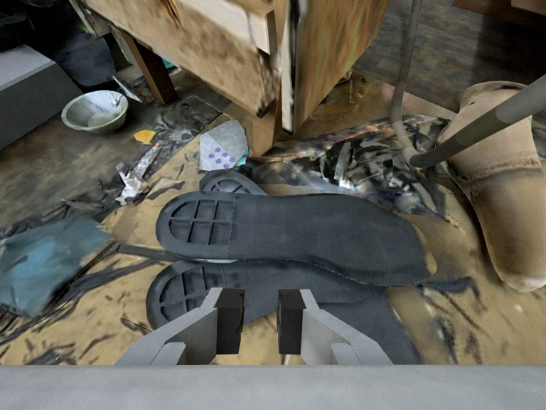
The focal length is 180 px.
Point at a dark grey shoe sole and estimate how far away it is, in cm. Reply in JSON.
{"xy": [197, 216], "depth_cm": 18.3}
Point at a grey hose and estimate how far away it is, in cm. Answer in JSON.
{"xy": [507, 114], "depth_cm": 12.4}
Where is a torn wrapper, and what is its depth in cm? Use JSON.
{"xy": [127, 193], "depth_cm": 22.7}
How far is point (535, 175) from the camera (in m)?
0.199
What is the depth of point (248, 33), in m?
0.128
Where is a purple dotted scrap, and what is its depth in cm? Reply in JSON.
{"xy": [216, 154], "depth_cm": 26.1}
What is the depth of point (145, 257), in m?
0.194
